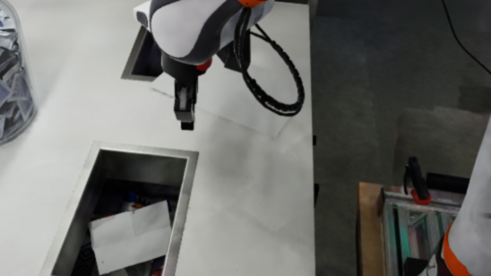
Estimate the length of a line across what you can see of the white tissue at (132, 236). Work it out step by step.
Actual span ≈ 9.0 cm
Opposite edges: (126, 211), (139, 262)
Apparent span = √((139 − 126)² + (262 − 211)²) = 53 px
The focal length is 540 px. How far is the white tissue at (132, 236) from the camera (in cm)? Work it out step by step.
Depth = focal length × actual span ÷ apparent span = 540 × 9.0 ÷ 53 = 91.7 cm
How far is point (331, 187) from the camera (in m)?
2.065
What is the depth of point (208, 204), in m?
0.874
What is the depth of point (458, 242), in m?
0.675
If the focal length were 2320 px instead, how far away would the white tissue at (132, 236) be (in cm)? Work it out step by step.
Depth = focal length × actual span ÷ apparent span = 2320 × 9.0 ÷ 53 = 394.0 cm
